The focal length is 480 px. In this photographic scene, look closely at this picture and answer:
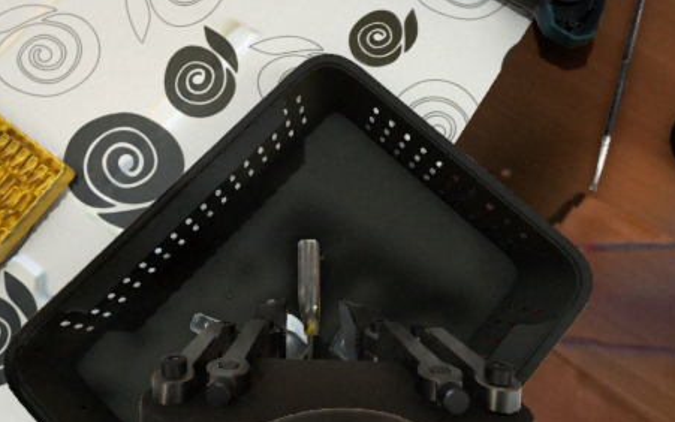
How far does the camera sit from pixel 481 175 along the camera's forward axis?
10.26 inches

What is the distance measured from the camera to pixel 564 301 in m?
0.256

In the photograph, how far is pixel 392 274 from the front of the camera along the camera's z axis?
29.6 cm

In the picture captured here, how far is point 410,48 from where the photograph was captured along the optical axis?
333mm

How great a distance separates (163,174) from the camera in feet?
0.979

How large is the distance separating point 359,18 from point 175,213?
0.626 feet

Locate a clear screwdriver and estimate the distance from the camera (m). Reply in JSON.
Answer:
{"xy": [304, 259], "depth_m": 0.281}

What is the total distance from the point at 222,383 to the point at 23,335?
17.2 cm

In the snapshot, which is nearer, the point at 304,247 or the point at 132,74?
the point at 304,247

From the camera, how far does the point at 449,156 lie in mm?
263

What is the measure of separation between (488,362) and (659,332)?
249 millimetres

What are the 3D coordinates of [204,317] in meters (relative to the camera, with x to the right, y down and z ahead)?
(-0.079, 0.063, 0.276)

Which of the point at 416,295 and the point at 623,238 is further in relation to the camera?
the point at 623,238

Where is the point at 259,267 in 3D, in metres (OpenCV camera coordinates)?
(-0.048, 0.034, 0.289)

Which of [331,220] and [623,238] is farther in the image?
[623,238]

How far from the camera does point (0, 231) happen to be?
0.273 m

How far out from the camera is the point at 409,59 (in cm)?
33.1

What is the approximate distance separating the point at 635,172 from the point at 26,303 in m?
0.392
